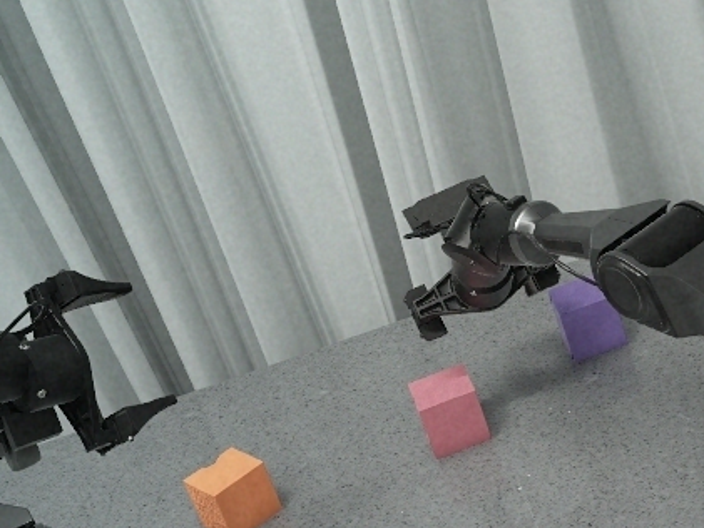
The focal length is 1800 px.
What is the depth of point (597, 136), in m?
2.054
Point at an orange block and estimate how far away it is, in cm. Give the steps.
Location: (223, 490)
Opposite edges: (212, 464), (256, 527)
Size in pixels = sqrt((256 - 212)**2 + (527 - 464)**2) = 77 px
Actual size ~ 7.7 cm
Depth = focal length * actual size / size in pixels = 1800 * 7.7 / 77 = 180.0 cm
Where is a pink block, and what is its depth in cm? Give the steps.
Location: (448, 425)
Opposite edges: (436, 374), (464, 449)
Size in pixels = sqrt((464 - 436)**2 + (449 - 374)**2) = 80 px
Actual size ~ 8.3 cm
Depth = focal length * actual size / size in pixels = 1800 * 8.3 / 80 = 186.8 cm
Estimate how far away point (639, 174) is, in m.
2.107
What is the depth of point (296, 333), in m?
2.108
